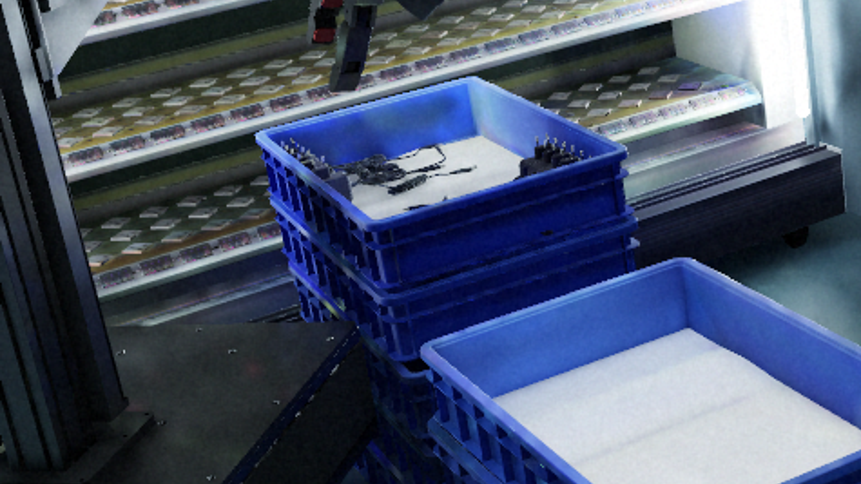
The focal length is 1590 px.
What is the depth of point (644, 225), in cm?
318.6
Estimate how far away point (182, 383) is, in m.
2.272
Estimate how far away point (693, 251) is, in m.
3.260
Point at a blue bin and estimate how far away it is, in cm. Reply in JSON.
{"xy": [381, 260], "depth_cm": 230.7}
